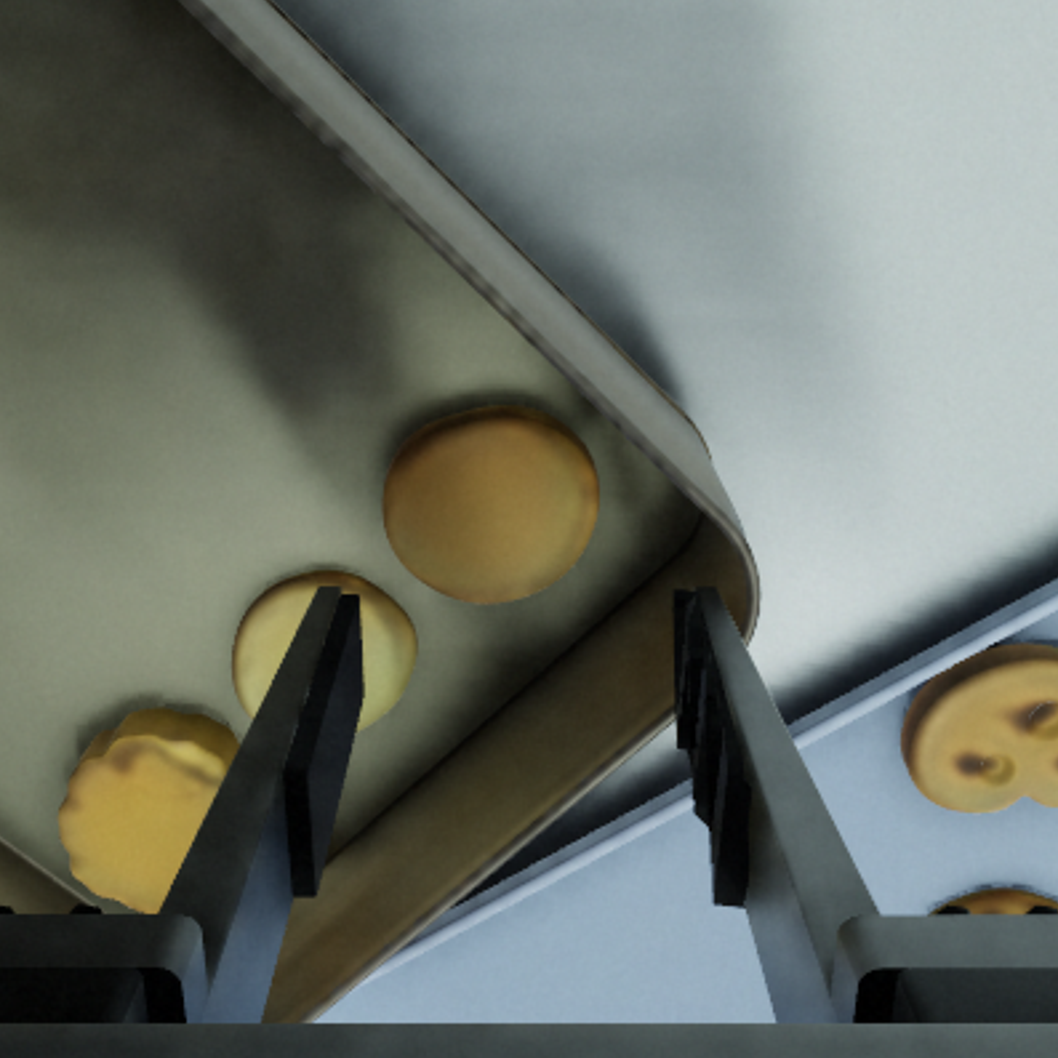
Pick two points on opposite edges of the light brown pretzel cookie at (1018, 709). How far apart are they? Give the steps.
Actual size ≈ 3.4 cm
Edge pixels: (1013, 645), (1025, 796)
Apparent size = √((1025 - 1013)² + (796 - 645)²) = 151 px
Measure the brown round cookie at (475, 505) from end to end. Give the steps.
Actual size ≈ 4.4 cm
Edge pixels: (381, 505), (598, 505)
Apparent size = 598 - 381 = 217 px
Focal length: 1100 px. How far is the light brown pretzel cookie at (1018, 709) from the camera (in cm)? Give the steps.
Distance from the camera = focal length × actual size / apparent size = 1100 × 3.4 / 151 = 24.8 cm
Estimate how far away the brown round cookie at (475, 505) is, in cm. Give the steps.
Distance from the camera = focal length × actual size / apparent size = 1100 × 4.4 / 217 = 22.3 cm
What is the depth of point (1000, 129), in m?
0.21
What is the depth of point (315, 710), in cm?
14.4
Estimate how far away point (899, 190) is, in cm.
21.6
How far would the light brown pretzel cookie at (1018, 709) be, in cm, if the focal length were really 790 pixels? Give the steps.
Distance from the camera = focal length × actual size / apparent size = 790 × 3.4 / 151 = 17.8 cm
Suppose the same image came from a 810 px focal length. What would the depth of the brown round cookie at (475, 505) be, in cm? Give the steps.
Distance from the camera = focal length × actual size / apparent size = 810 × 4.4 / 217 = 16.4 cm
